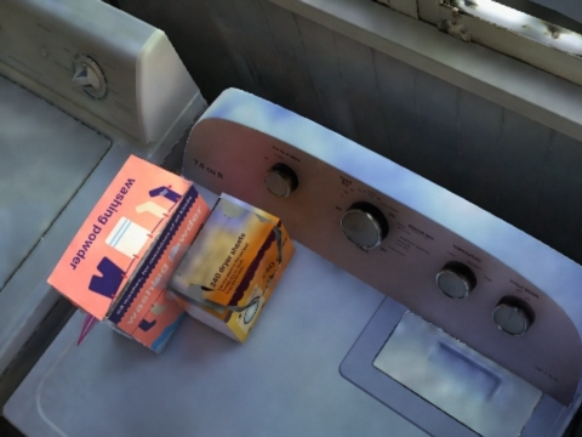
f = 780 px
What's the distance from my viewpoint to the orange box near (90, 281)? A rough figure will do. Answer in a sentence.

In camera coordinates, the orange box near (90, 281) has a depth of 106cm.

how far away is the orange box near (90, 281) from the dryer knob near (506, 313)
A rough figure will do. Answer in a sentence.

The dryer knob near (506, 313) and the orange box near (90, 281) sit about 56cm from each other.

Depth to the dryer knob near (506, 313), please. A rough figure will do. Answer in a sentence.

The camera sees the dryer knob near (506, 313) at a depth of 104cm.

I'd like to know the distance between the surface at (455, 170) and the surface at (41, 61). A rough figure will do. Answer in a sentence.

The vector from the surface at (455, 170) to the surface at (41, 61) has a length of 81cm.

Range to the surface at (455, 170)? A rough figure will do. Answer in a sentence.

Along the camera's viewing axis, the surface at (455, 170) is 151cm out.

